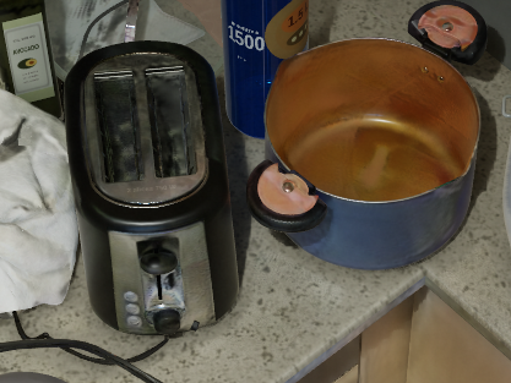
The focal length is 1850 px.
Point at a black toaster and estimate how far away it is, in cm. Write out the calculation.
Position in the image: (140, 263)
Opposite edges: (133, 41), (168, 335)
Apparent size = √((168 - 133)² + (335 - 41)²) = 296 px
Actual size ≈ 29.8 cm
Depth = focal length × actual size / apparent size = 1850 × 29.8 / 296 = 186.2 cm
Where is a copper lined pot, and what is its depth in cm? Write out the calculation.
Position in the image: (398, 160)
Opposite edges: (347, 267), (380, 36)
Apparent size = √((380 - 347)² + (267 - 36)²) = 233 px
Actual size ≈ 25.3 cm
Depth = focal length × actual size / apparent size = 1850 × 25.3 / 233 = 200.9 cm
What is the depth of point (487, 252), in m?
1.99
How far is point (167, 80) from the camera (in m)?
1.87
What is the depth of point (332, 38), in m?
2.14
